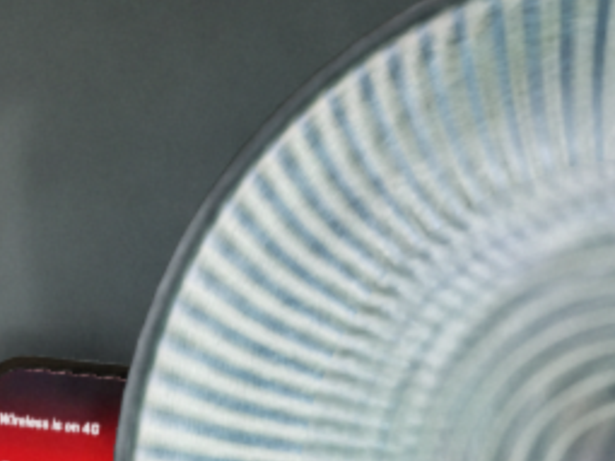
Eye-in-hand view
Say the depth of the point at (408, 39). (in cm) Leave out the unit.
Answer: 20.8
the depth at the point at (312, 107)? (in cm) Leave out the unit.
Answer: 20.6
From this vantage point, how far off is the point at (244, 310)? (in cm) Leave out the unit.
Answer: 22.5
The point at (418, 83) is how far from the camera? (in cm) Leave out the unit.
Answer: 22.0
